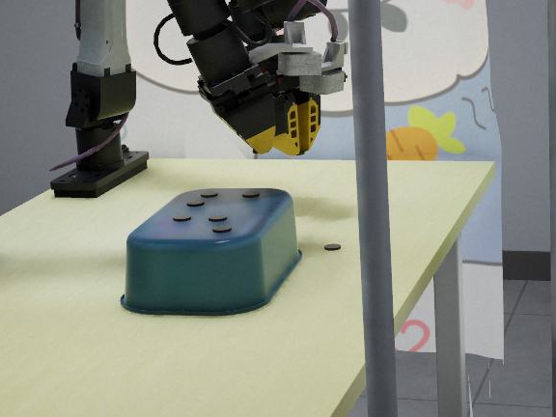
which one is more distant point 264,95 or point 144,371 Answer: point 264,95
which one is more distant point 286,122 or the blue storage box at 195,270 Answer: point 286,122
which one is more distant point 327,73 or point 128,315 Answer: point 327,73
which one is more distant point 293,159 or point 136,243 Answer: point 293,159
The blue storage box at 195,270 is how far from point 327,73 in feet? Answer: 1.2 feet
